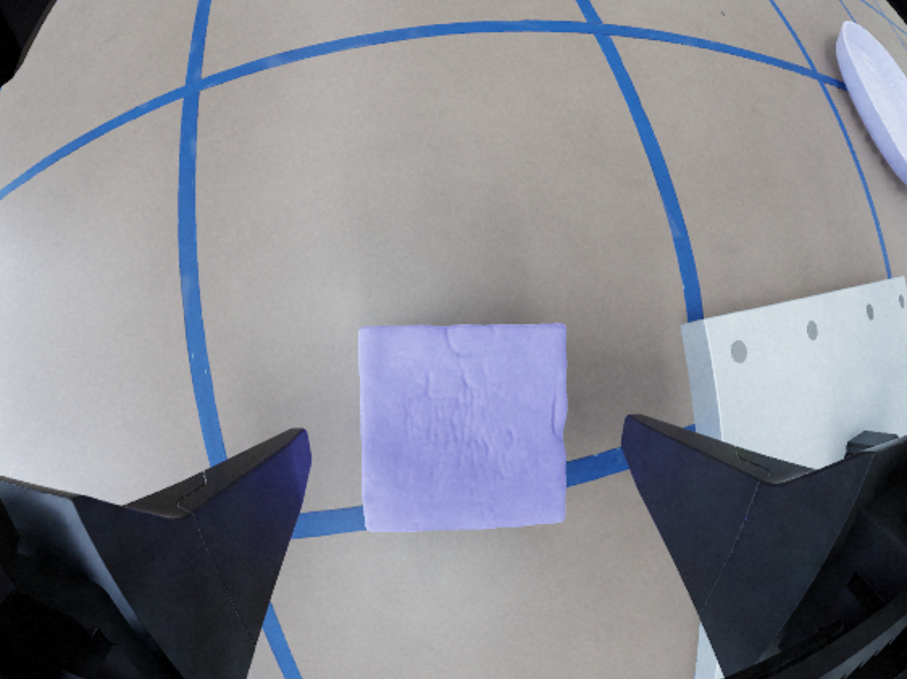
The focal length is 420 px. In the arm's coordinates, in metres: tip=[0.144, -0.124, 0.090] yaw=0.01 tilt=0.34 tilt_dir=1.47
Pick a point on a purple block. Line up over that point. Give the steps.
Purple block: at (436, 445)
Spot straight below the gripper: (467, 439)
Gap right in the picture ≈ -0.009 m
Gap up in the picture ≈ -0.001 m
Picture right, in the arm's axes = (cos(yaw), sin(yaw)) = (cos(0.01), sin(0.01)) = (1.000, 0.010)
Picture up, in the arm's axes = (-sin(yaw), cos(yaw)) = (-0.010, 1.000)
Move = gap right * picture right + gap up * picture up = -0.009 * (1.000, 0.010) + (-0.001) * (-0.010, 1.000) = (-0.009, -0.001) m
Goal = tip + move = (0.144, -0.124) + (-0.009, -0.001) = (0.135, -0.125) m
Distance to move = sqrt((-0.009)^2 + (-0.001)^2) = 0.009 m
Lined up before the move (within 0.02 m)? 0.009 < 0.02, so yes
